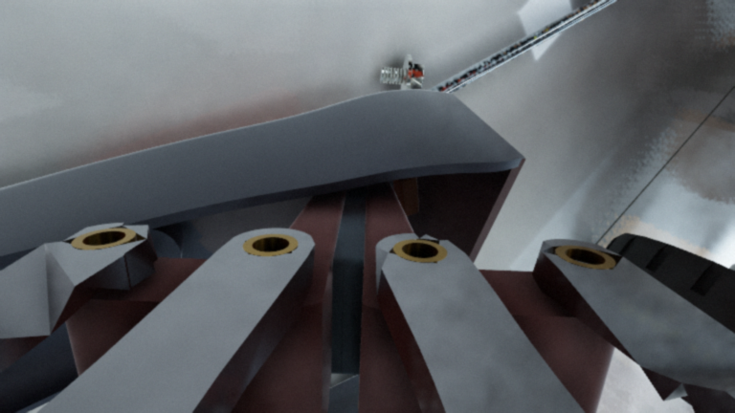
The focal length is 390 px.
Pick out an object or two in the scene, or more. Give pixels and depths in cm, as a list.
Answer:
- silver screw [409, 73]: 13.5 cm

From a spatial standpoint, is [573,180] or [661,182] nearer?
[573,180]

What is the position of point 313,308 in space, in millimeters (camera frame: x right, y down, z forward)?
(-6, 11, 40)

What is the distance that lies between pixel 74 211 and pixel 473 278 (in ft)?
0.24

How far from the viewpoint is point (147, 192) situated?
2.93 inches

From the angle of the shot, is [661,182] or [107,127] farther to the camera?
[661,182]

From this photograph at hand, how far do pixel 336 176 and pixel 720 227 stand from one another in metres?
0.57

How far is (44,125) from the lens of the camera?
0.10 m

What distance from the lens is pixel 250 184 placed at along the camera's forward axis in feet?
0.24

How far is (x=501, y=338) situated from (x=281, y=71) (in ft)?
0.39

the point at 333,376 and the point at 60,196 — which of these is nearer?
the point at 60,196

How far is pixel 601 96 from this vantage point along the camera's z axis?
0.22 metres

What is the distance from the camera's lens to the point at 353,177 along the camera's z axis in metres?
0.07

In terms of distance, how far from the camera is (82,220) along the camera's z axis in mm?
69

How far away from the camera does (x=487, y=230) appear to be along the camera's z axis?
0.280 feet

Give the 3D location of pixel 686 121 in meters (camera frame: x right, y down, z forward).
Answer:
(0.240, -0.064, 0.291)

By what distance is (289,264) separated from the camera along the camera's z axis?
1.52 inches

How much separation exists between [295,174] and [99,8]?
0.239ft
